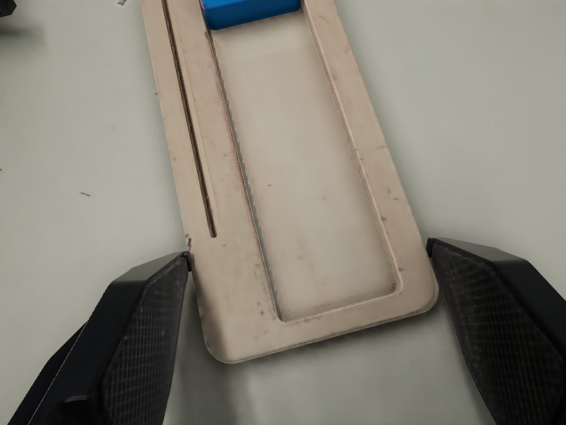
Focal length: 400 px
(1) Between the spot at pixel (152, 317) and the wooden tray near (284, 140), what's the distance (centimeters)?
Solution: Estimated: 6.8cm.
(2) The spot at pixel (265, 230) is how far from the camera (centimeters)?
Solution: Depth: 11.4cm.
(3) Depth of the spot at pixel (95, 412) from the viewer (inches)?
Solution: Close to 2.2in.
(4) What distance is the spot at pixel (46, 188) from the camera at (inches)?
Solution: It's roughly 4.9in from the lens.
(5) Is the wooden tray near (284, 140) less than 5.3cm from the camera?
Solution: No
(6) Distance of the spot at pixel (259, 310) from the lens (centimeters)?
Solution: Roughly 10.3cm.
